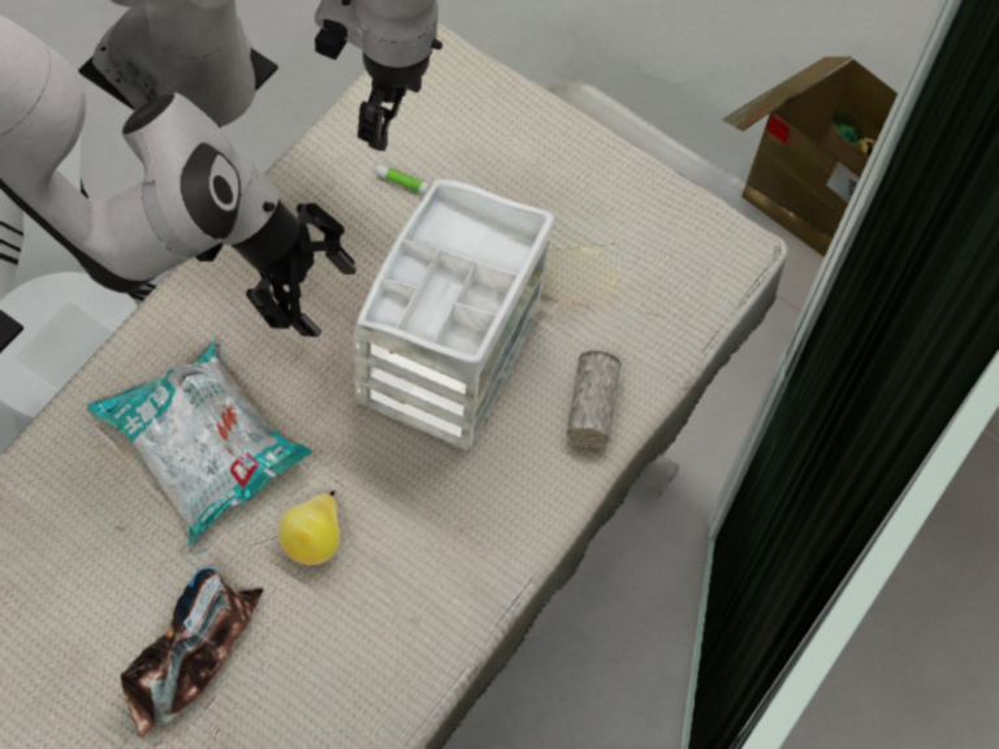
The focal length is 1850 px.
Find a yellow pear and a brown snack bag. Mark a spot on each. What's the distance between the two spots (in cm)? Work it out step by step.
Yellow pear: at (318, 529), depth ≈ 214.8 cm
Brown snack bag: at (186, 669), depth ≈ 209.1 cm
Difference across the image ≈ 20.9 cm
Depth difference = 214.8 - 209.1 = 5.7 cm
Total distance = √(difference across the image² + depth difference²) = √(20.9² + 5.7²) = 21.7 cm
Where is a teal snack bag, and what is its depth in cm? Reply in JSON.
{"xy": [212, 475], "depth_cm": 220.6}
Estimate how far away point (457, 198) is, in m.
2.19
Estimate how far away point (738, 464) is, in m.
2.79
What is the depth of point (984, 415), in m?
1.05
